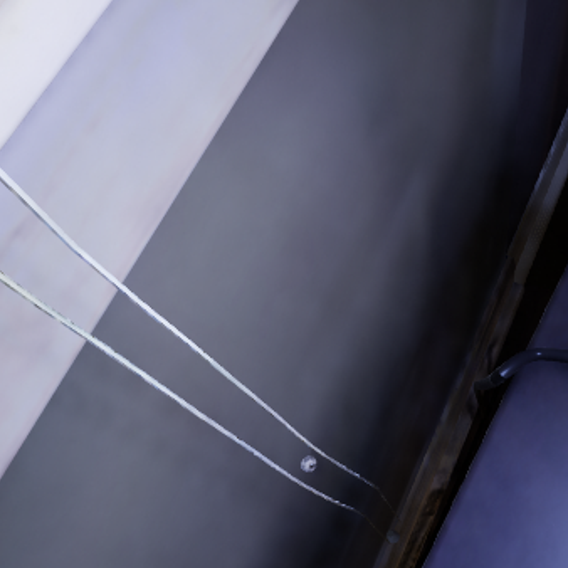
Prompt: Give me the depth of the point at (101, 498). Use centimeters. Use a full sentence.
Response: The distance from the camera to the point at (101, 498) is 21.4 cm.

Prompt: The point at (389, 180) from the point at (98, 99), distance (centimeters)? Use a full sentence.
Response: The distance separating the point at (389, 180) and the point at (98, 99) is roughly 26.3 cm.

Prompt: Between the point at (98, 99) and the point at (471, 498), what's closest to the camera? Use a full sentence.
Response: Between the point at (98, 99) and the point at (471, 498), the one more in the foreground is the point at (98, 99).

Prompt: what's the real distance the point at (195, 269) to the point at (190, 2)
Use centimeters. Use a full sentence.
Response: As the crow flies, the point at (195, 269) to the point at (190, 2) is 9.5 cm.

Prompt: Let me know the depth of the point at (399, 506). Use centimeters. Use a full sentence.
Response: The point at (399, 506) is at a depth of 74.1 cm.

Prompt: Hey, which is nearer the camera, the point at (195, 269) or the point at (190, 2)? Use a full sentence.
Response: The point at (195, 269) and the point at (190, 2) differ in depth, and the closer of them is the point at (190, 2).

